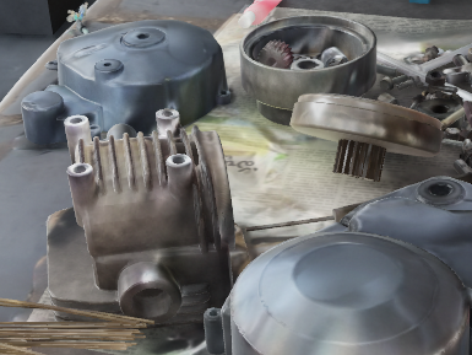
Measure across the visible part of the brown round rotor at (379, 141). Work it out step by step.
Physical size ≈ 11.0 cm
Edges: (290, 124), (438, 153)
Apparent size = √((438 - 290)² + (153 - 124)²) = 151 px
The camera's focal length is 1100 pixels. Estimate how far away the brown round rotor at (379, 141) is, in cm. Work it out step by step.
Depth = focal length · physical size / apparent size = 1100 · 11.0 / 151 = 80.1 cm
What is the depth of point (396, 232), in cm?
66.5
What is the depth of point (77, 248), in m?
0.755
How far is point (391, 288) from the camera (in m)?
0.589
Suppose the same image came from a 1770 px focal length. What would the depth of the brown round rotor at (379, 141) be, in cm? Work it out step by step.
Depth = focal length · physical size / apparent size = 1770 · 11.0 / 151 = 128.9 cm
